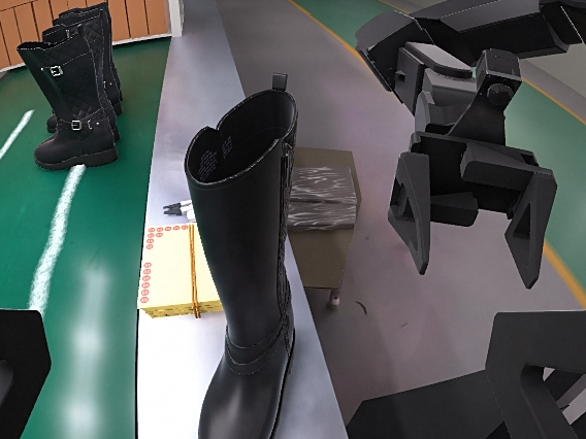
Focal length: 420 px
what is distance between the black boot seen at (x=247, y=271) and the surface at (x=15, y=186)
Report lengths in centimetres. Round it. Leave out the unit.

86

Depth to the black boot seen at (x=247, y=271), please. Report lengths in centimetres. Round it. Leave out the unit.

30

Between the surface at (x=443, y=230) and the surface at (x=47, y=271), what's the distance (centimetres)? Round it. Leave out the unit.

170

